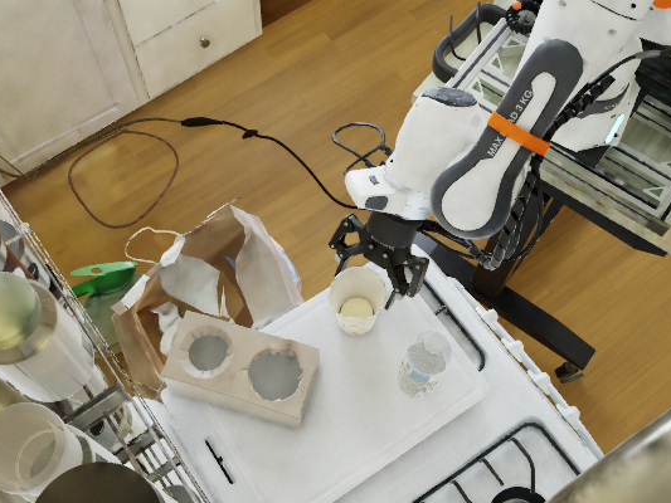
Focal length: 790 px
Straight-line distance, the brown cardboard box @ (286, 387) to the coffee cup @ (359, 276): 0.21 m.
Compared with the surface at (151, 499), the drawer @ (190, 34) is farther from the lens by 2.12 m.
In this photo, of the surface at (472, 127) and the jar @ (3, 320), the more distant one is the surface at (472, 127).
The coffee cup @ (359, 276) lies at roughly 1.23 m from the camera.
